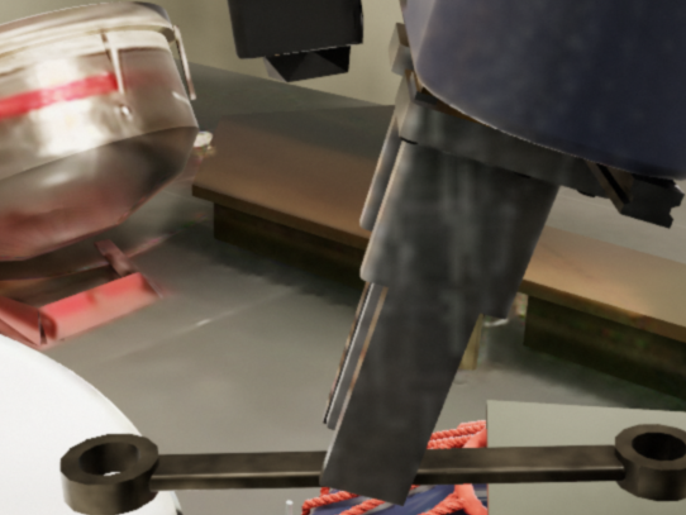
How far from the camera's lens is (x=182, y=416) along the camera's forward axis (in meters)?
1.394

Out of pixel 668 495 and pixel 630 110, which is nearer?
pixel 630 110

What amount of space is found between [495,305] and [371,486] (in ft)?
0.162

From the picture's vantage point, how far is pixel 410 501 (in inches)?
26.08

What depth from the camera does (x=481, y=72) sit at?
0.141m

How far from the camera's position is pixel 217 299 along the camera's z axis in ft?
5.765

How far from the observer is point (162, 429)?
4.469ft

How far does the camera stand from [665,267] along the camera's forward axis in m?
1.519

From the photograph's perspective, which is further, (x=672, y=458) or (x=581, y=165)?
(x=672, y=458)

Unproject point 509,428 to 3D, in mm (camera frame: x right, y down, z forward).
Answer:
(102, 104, 672)

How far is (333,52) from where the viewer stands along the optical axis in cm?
21.0

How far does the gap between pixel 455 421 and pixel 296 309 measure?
41.0cm

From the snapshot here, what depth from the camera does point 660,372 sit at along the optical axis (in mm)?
1474

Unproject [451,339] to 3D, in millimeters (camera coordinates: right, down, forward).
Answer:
(21, 16, 218)

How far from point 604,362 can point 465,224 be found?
53.77 inches

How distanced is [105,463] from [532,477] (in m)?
0.097

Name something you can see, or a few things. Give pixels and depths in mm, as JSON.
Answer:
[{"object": "metal wrench", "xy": [675, 451], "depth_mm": 251}]
